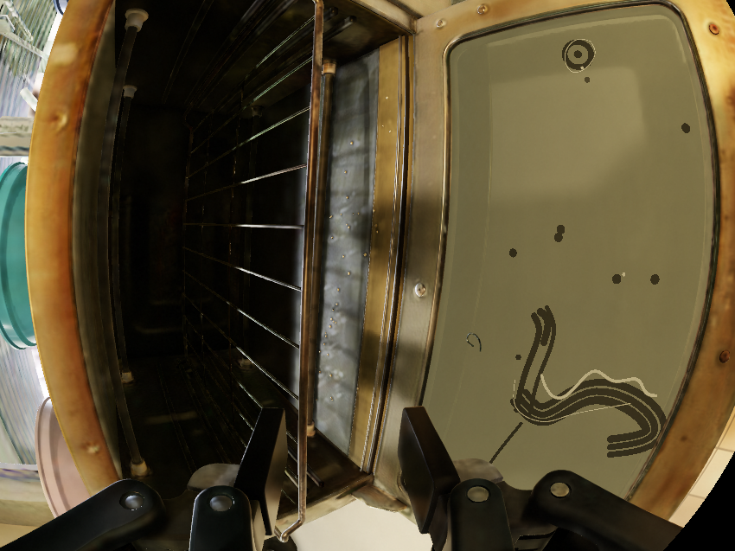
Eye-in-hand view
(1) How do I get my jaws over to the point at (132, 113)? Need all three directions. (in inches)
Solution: 9.4 inches left, 8.0 inches up, 9.0 inches forward.
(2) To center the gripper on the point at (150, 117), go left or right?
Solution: Left.
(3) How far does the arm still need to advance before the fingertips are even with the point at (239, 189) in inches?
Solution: 12.6 inches.
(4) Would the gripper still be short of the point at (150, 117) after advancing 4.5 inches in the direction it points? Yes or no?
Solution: Yes.
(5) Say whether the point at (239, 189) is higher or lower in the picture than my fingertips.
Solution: Higher.
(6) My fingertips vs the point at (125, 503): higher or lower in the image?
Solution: Higher.
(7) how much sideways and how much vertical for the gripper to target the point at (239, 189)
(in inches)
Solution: 4.8 inches left, 4.5 inches up.
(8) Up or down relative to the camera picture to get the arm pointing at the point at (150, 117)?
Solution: Up.
